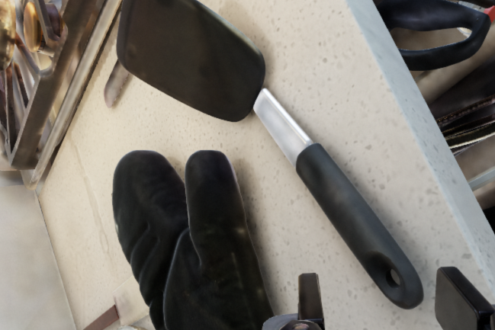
Query: how far is the black oven mitts at 205,242 off the gripper centerline, left or right? Answer in a sentence.
Result: Seen from the wrist camera, the black oven mitts at 205,242 are offset from the fingertips by 95 mm to the left.
Query: Check the distance from my fingertips to the black tools at 423,8. Answer in a sentence.
Result: From the fingertips, the distance to the black tools at 423,8 comes to 249 mm.
Query: Tell me the gap between the fingertips and the black turner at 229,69. Answer in a sentence.
Result: The distance separating the black turner from the fingertips is 214 mm.
